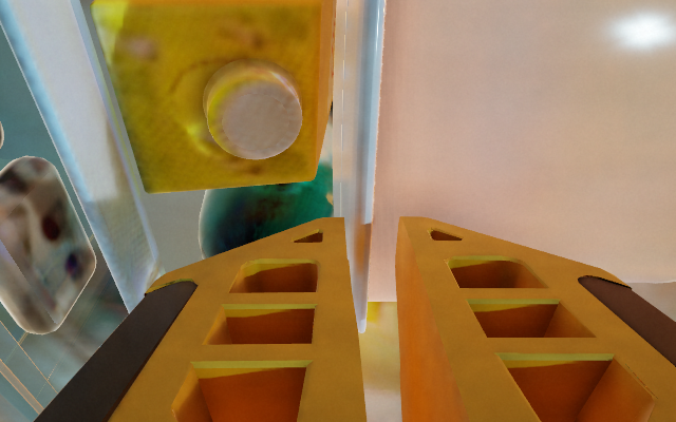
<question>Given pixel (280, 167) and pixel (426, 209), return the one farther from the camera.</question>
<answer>pixel (280, 167)</answer>
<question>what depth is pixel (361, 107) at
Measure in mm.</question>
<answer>74 mm</answer>
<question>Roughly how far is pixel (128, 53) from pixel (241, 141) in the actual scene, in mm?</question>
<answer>43 mm</answer>
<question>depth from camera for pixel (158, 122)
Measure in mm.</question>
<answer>161 mm</answer>
